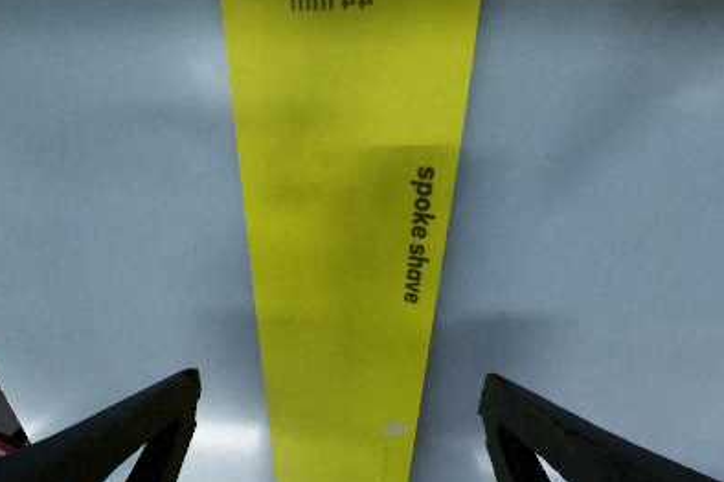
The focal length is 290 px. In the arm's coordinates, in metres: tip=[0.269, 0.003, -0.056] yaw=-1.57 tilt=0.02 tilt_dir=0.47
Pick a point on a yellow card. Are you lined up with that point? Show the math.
Yellow card: at (346, 81)
Spot straight below the gripper: (337, 322)
Gap right in the picture ≈ 0.002 m
Gap up in the picture ≈ 0.089 m
Picture right, in the arm's axes = (cos(yaw), sin(yaw)) = (cos(-1.57), sin(-1.57)) = (0.001, -1.000)
Picture up, in the arm's axes = (-sin(yaw), cos(yaw)) = (1.000, 0.001)
Move = gap right × picture right + gap up × picture up = 0.002 × (0.001, -1.000) + 0.089 × (1.000, 0.001) = (0.089, -0.002) m
New position = tip + move = (0.269, 0.003) + (0.089, -0.002) = (0.358, 0.001) m
Length of the move = √(0.089² + (-0.002)²) = 0.089 m
Lined up (within 0.02 m)? 0.089 ≥ 0.02, so no
